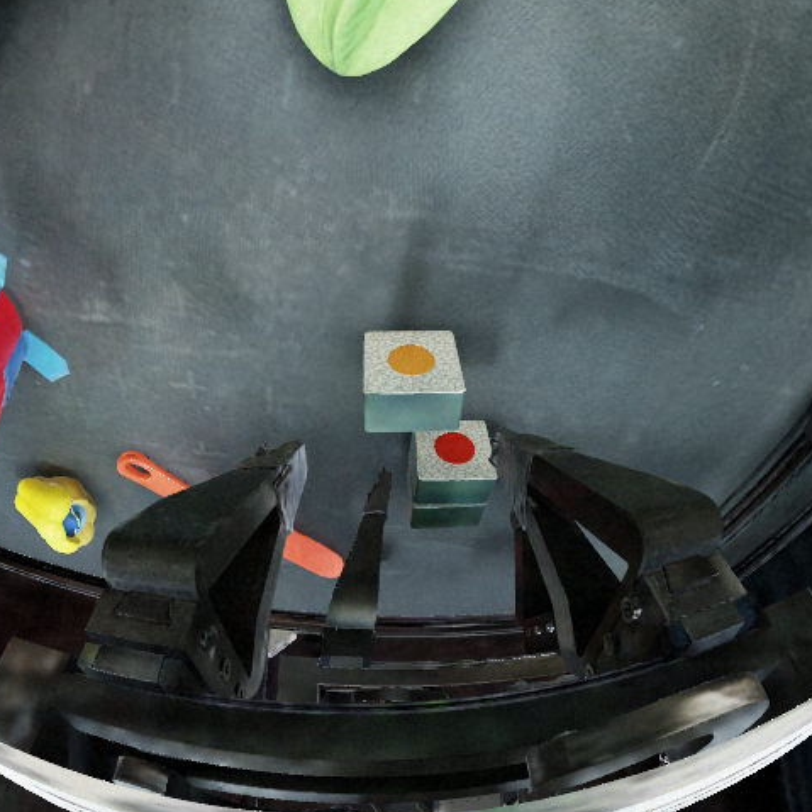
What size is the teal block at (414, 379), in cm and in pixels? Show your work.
Real size ≈ 4.2 cm
Edge pixels: (414, 330), (414, 432)
Apparent size = 432 - 330 = 102 px
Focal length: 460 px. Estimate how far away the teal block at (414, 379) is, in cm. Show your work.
Distance from the camera = focal length * real size / apparent size = 460 * 4.2 / 102 = 18.9 cm
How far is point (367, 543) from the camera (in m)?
0.18
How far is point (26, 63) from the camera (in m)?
0.11
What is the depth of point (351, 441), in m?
0.24
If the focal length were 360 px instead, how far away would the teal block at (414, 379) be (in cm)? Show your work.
Distance from the camera = focal length * real size / apparent size = 360 * 4.2 / 102 = 14.8 cm
